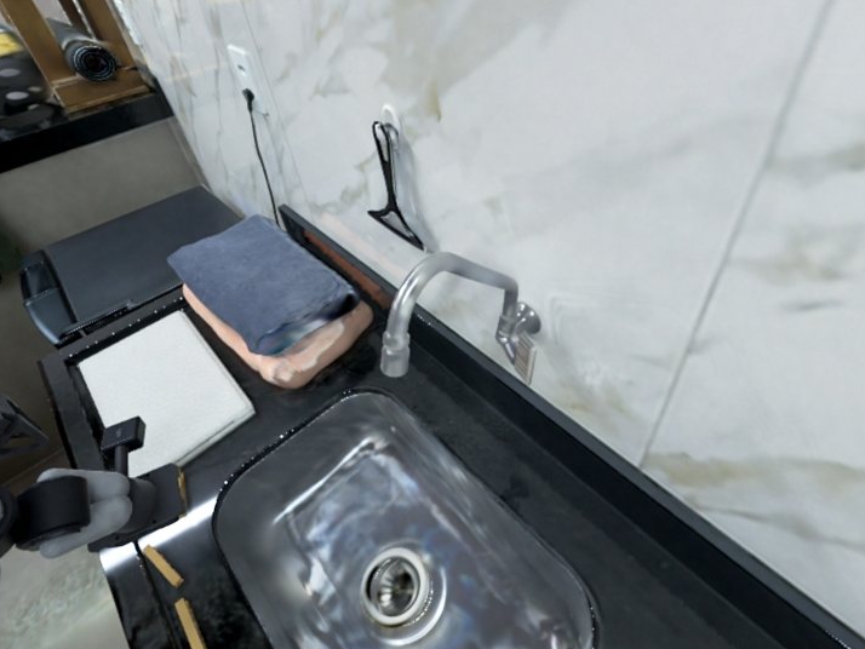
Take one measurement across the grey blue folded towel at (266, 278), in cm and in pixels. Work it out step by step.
Actual span: about 22.4 cm
Edge pixels: (222, 322), (301, 244)
Span in pixels = sqrt((301 - 222)^2 + (322 - 244)^2) = 111 px
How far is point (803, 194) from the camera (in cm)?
30.8
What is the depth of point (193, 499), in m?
0.723
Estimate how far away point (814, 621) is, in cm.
48.2
